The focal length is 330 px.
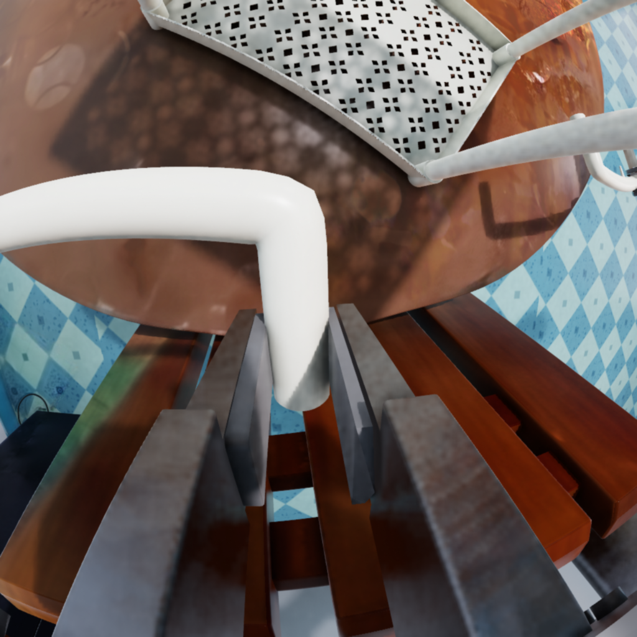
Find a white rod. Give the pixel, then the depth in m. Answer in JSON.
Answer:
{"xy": [611, 137], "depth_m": 0.073}

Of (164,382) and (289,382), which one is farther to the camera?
(164,382)

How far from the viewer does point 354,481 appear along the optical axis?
41mm

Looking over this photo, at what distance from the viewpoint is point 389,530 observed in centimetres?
3.2

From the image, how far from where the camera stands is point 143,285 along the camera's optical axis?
253mm

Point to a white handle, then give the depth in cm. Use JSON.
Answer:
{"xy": [183, 202], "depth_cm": 5.3}

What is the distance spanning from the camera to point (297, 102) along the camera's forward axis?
230 mm

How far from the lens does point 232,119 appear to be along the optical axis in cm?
22.7

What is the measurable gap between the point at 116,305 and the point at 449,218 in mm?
311

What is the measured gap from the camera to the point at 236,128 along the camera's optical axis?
9.05 inches

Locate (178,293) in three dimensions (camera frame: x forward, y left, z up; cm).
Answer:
(26.0, 11.8, 2.1)

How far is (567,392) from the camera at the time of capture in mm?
193

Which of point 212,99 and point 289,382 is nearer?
point 289,382

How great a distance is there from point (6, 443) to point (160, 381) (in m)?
1.26

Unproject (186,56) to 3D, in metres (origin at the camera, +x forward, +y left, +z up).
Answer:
(0.203, 0.114, 0.226)

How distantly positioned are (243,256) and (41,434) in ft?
4.25

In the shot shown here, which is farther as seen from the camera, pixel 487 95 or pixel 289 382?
pixel 487 95

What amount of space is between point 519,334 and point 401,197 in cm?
17.6

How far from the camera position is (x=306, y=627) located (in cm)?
117.9
